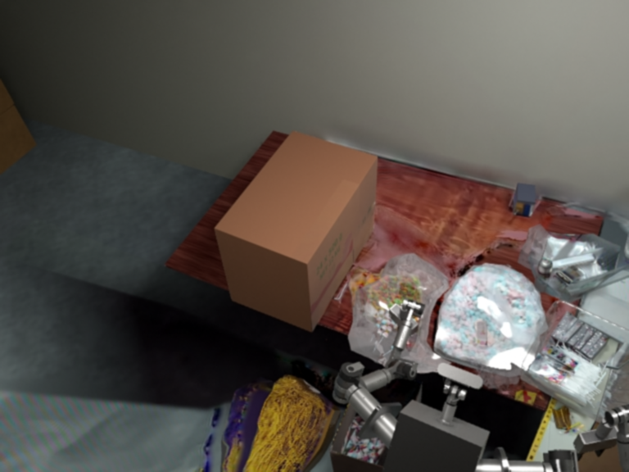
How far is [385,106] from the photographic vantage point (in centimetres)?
357.0

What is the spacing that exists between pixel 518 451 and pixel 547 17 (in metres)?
2.123

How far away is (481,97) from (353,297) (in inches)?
48.11

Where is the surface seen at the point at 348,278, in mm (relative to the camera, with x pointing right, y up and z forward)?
(179, -222, 3290)

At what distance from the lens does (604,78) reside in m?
2.844

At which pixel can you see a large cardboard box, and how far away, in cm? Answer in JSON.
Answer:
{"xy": [282, 274], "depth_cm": 283.8}

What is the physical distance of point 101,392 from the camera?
370.6 cm

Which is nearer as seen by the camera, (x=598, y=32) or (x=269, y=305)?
(x=598, y=32)

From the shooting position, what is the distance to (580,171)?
326.7 centimetres

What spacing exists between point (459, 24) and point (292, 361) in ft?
6.767

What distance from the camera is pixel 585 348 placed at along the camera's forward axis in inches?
110.46

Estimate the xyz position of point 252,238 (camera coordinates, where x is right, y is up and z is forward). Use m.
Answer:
(-0.275, -0.009, 2.783)

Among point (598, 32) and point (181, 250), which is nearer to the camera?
point (598, 32)

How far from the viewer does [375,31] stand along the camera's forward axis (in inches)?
127.59

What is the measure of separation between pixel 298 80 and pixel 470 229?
134.1 centimetres

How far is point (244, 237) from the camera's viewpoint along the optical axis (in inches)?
109.81

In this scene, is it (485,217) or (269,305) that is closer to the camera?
(269,305)

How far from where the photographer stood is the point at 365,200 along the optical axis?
3138mm
